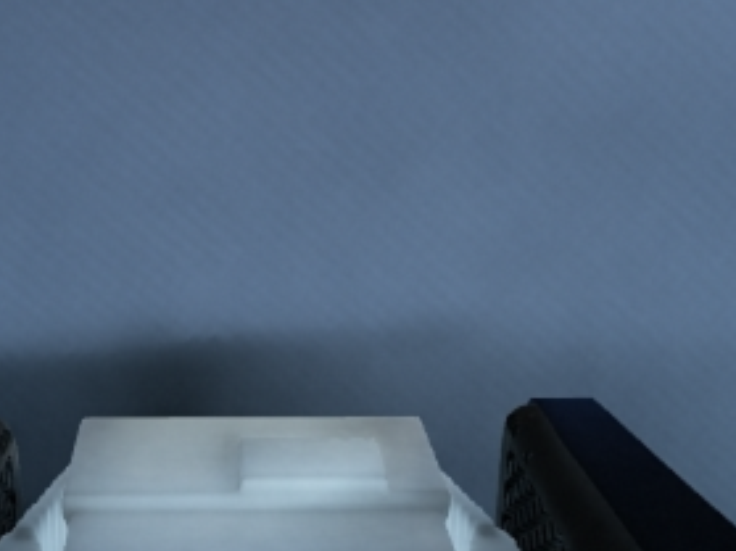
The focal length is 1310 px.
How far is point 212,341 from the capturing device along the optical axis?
0.397 feet

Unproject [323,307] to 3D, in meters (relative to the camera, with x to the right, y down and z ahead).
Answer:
(-0.004, 0.003, 0.121)

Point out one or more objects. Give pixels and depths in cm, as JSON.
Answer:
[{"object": "white connector", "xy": [270, 541], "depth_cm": 7.5}]

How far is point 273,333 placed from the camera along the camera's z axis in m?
0.121

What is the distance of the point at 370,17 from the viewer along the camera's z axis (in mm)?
113

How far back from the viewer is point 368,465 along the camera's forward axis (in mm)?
81

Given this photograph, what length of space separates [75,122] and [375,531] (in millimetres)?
54

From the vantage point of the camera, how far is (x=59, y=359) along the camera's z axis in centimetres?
12.1

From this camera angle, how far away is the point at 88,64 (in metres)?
0.113

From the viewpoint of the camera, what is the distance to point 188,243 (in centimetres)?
11.8

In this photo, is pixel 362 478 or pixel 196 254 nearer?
pixel 362 478

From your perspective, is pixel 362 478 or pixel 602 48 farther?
pixel 602 48

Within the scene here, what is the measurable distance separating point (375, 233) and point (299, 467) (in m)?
0.042

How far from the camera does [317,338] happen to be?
0.122 metres

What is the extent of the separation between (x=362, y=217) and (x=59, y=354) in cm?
3.1

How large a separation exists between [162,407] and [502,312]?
0.033 metres

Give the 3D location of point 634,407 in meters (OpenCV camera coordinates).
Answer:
(0.025, 0.012, 0.126)
